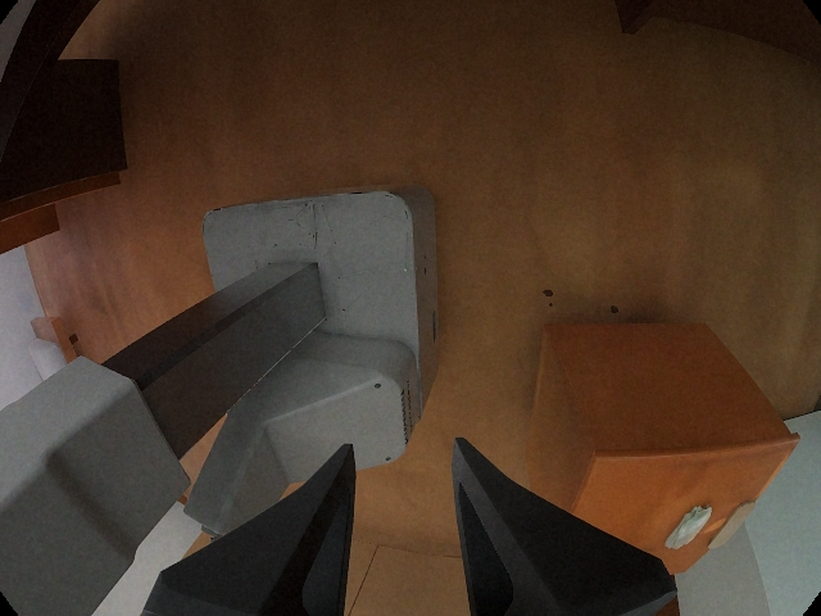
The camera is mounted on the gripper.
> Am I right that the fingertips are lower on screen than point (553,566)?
no
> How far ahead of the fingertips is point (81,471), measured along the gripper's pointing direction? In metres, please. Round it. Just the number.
0.04
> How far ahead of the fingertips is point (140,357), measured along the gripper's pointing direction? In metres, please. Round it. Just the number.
0.21
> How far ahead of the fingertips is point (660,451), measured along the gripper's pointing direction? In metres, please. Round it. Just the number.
0.16
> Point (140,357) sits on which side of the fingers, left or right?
left
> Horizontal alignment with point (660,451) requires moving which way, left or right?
right
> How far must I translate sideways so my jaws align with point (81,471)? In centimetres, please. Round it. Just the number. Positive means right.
-29
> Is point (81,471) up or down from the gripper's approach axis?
down
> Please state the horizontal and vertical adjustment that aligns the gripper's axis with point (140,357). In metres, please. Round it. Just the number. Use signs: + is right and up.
-0.32, -0.08
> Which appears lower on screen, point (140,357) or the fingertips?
the fingertips
